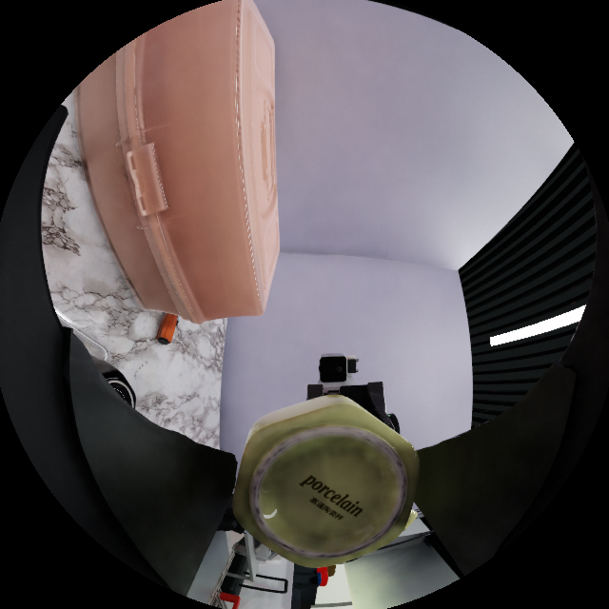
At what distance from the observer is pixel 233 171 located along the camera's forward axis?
156 mm

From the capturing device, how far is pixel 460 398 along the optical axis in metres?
0.639

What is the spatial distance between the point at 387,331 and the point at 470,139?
2.123 ft

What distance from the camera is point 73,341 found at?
0.015 meters

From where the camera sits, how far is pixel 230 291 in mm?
250

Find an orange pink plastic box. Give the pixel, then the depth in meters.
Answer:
[197,222], 0.184 meters

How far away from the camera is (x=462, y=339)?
71.2 centimetres

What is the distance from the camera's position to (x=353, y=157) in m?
0.407

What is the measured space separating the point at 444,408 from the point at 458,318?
14.45 inches

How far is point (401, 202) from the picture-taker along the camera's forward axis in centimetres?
52.0

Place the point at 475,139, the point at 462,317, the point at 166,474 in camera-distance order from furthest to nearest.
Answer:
the point at 462,317 > the point at 475,139 > the point at 166,474

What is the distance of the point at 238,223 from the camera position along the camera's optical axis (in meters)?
0.190

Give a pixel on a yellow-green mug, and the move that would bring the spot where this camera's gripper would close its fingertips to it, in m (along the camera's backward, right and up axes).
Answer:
(348,481), offset (0.020, 0.006, 0.005)

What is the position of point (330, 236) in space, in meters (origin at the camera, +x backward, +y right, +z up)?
(-0.709, 0.089, 0.231)

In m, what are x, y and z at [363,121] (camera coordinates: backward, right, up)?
(-0.314, 0.119, 0.365)

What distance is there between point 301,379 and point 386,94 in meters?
0.783

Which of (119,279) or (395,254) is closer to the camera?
(119,279)

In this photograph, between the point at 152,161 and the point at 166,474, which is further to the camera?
the point at 152,161

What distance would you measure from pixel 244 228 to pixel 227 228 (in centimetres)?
1.6
